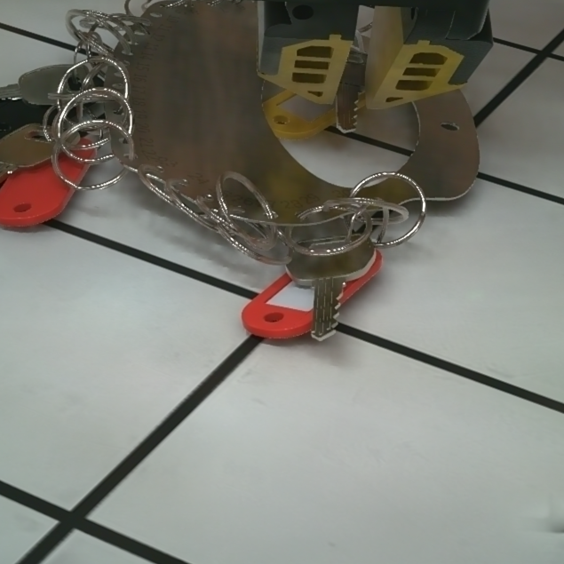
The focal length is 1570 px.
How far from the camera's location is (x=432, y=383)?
1.301ft

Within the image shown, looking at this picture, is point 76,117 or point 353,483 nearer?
point 353,483

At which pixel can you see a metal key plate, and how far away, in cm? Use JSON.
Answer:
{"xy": [186, 128], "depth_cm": 46.9}

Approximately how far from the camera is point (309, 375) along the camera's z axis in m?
0.395

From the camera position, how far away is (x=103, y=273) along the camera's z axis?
0.427 meters

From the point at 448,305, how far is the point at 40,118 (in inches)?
5.81

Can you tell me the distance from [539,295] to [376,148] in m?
0.090

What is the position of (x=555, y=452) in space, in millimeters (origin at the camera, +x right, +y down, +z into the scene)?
(65, 41, 377)

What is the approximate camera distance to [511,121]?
1.719 feet

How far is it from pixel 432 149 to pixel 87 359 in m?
0.147

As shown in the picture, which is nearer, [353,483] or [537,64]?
[353,483]

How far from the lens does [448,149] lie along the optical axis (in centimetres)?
49.0

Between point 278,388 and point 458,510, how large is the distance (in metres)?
0.058

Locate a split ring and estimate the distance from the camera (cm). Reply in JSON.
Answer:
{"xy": [358, 186], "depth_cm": 44.8}

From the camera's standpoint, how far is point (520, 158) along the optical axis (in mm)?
502

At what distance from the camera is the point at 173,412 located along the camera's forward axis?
378 mm

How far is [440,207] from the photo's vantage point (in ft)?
1.548

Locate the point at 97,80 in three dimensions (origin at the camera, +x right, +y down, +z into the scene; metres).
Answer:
(-0.060, -0.066, 0.513)

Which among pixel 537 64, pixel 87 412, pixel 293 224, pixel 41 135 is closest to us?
pixel 87 412
